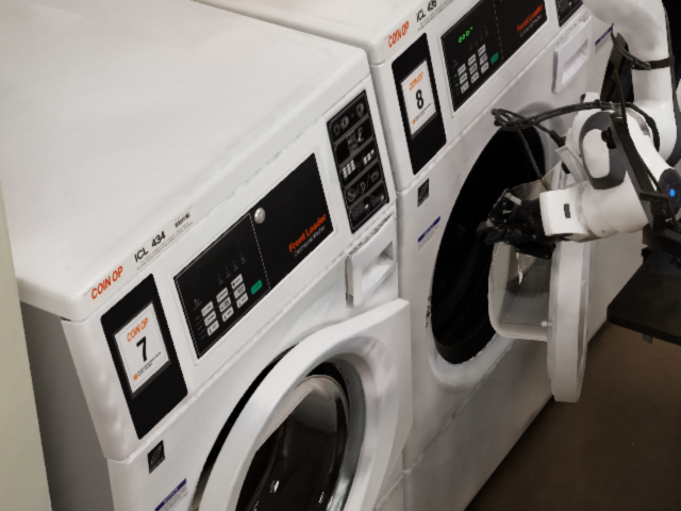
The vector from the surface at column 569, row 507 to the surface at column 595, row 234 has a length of 1.00 metres.
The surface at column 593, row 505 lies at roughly 3.72 metres from the camera.
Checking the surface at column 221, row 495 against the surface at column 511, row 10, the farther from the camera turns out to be the surface at column 511, row 10.
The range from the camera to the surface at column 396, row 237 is 3.01 metres.
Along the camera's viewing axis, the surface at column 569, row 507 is 3.71 metres out.
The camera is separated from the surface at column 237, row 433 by 2.72 metres.
